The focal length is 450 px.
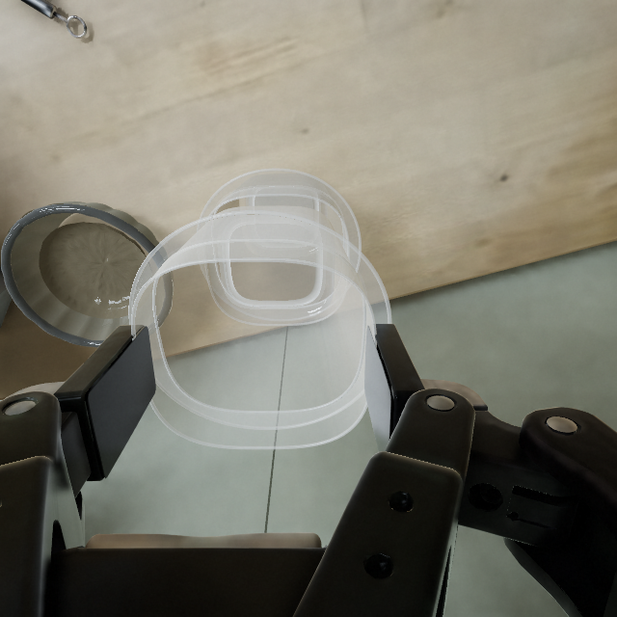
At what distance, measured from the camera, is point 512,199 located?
0.806 feet

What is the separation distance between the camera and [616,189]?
24.3 centimetres

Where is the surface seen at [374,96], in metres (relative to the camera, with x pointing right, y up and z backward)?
(0.032, 0.103, -0.220)

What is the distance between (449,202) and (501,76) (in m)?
0.06

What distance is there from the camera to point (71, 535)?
7.1cm

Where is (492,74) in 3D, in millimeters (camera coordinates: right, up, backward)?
(87, 111, -215)

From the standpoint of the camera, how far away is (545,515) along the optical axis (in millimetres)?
76

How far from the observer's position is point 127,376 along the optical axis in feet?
0.36

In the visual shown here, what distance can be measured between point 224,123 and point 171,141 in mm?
29

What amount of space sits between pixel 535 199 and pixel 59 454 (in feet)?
0.82

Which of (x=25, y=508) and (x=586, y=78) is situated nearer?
(x=25, y=508)

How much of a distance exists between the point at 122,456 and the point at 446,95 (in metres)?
0.25

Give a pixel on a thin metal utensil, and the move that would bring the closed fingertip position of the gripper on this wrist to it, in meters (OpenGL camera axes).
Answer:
(44, 5), offset (-0.100, 0.143, -0.065)

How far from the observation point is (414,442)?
70 millimetres

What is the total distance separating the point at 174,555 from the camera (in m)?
0.06

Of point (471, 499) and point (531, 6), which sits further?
point (531, 6)

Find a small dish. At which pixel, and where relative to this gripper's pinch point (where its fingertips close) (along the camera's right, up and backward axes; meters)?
[73,263], offset (-0.120, 0.037, -0.127)

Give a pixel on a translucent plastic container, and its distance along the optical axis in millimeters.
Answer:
[226,279], 177 millimeters

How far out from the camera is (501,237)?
0.844ft

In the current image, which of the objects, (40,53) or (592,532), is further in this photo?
(40,53)
